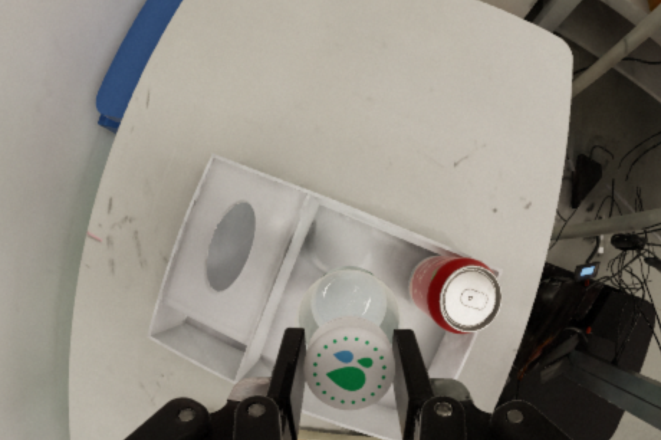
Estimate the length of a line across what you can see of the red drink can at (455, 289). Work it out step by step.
Physical size ≈ 6.2 cm
Opposite edges: (455, 257), (455, 333)
Size in pixels = 333 − 257 = 76 px
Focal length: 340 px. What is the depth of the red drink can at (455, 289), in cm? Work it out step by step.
Depth = focal length × physical size / size in pixels = 340 × 6.2 / 76 = 27.7 cm
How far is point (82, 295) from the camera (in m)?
0.370
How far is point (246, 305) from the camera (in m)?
0.296
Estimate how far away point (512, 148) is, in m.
0.377
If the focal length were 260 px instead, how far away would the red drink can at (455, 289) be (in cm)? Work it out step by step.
Depth = focal length × physical size / size in pixels = 260 × 6.2 / 76 = 21.2 cm
